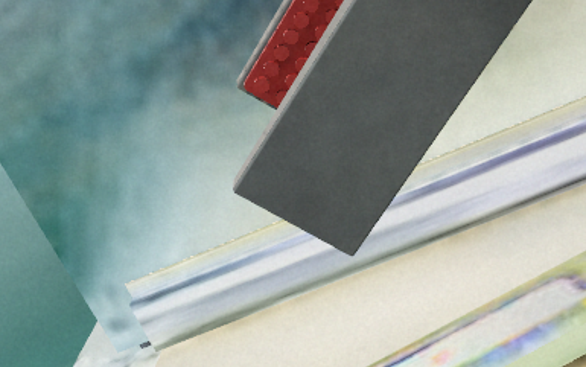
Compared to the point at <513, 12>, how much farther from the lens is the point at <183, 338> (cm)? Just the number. 16.9
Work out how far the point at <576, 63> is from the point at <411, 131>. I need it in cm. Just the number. 13.8
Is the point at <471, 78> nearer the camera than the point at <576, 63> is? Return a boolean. True
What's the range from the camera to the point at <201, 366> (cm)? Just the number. 34.1
